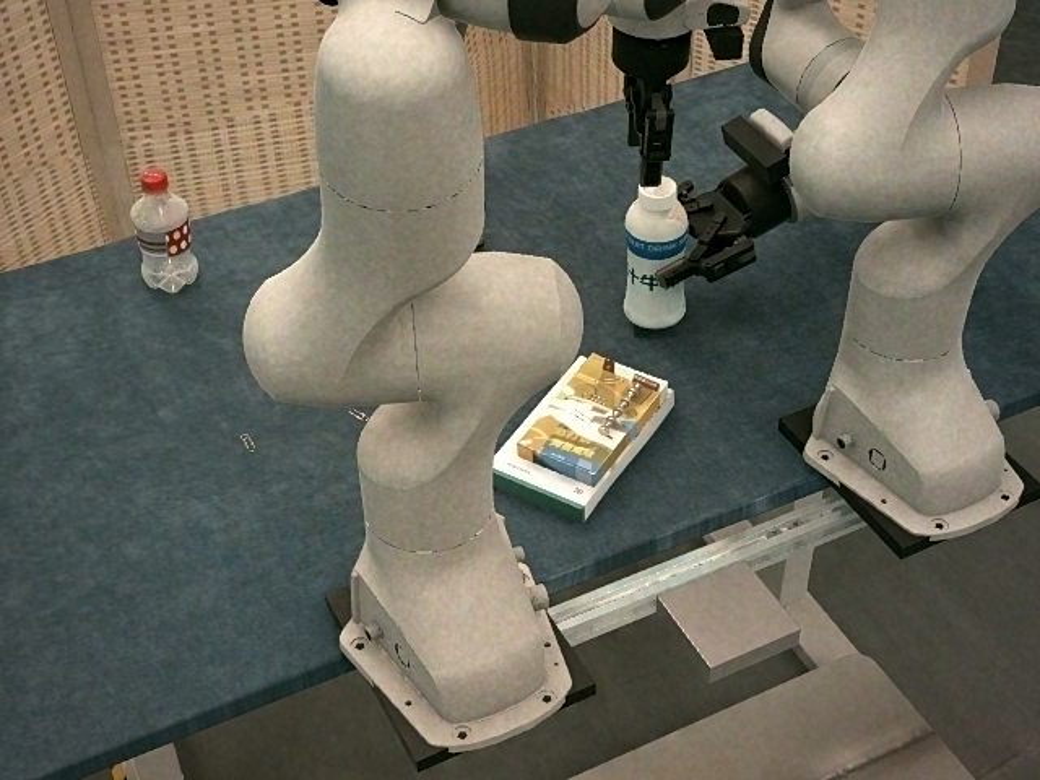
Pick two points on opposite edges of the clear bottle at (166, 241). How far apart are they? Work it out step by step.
Actual span ≈ 6.0 cm
Opposite edges: (138, 246), (191, 237)
Span in pixels = √((191 - 138)² + (246 - 237)²) = 54 px
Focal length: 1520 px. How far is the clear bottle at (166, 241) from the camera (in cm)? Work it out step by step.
Depth = focal length · actual span / span in pixels = 1520 · 6.0 / 54 = 168.9 cm
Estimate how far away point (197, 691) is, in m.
1.332
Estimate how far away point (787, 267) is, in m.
1.770
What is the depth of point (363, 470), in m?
1.221
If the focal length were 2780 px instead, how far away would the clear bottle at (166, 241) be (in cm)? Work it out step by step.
Depth = focal length · actual span / span in pixels = 2780 · 6.0 / 54 = 308.9 cm
